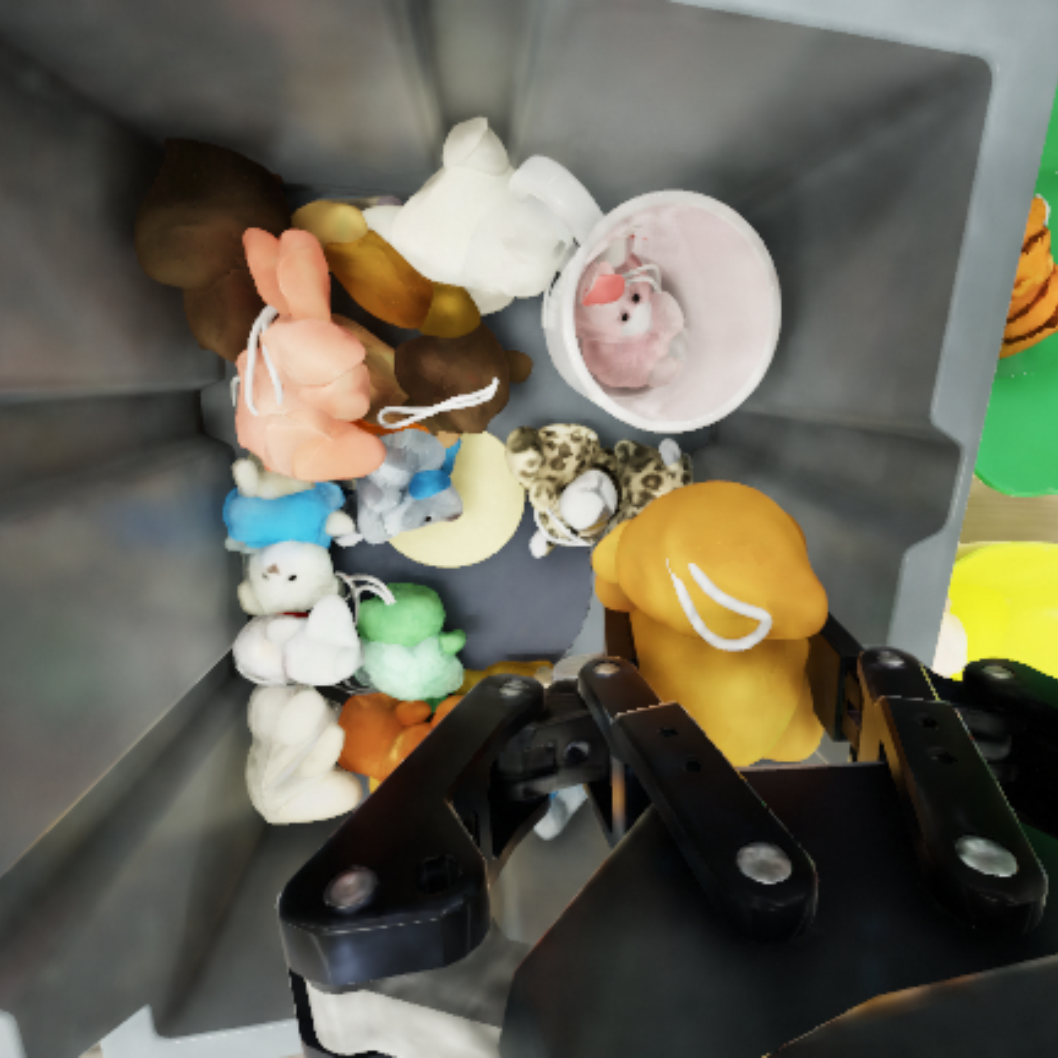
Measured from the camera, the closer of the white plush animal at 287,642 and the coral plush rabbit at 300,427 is the coral plush rabbit.
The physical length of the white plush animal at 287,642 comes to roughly 5 cm.
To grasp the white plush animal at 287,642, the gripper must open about 3 cm.
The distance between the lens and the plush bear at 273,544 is 26 cm.
